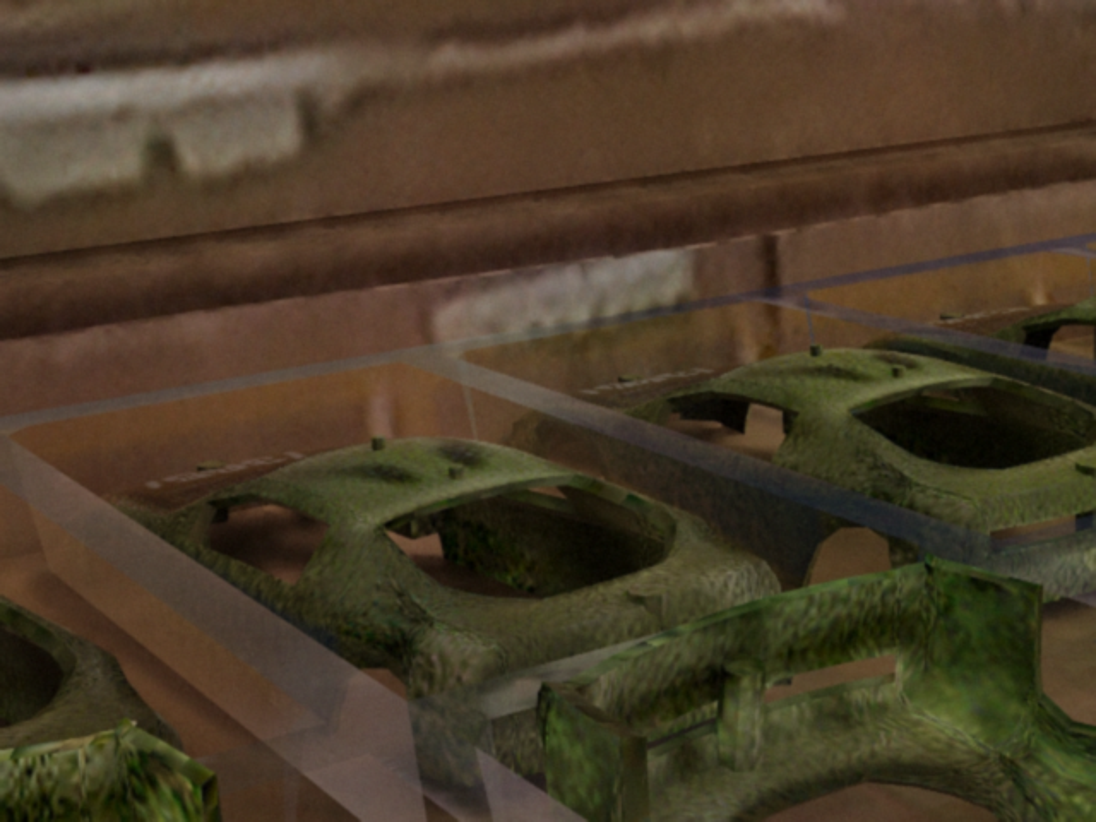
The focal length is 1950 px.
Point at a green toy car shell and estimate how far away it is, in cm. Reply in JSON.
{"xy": [983, 725], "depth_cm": 19.1}
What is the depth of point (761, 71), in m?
0.41
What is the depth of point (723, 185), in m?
0.40
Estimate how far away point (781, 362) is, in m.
0.32
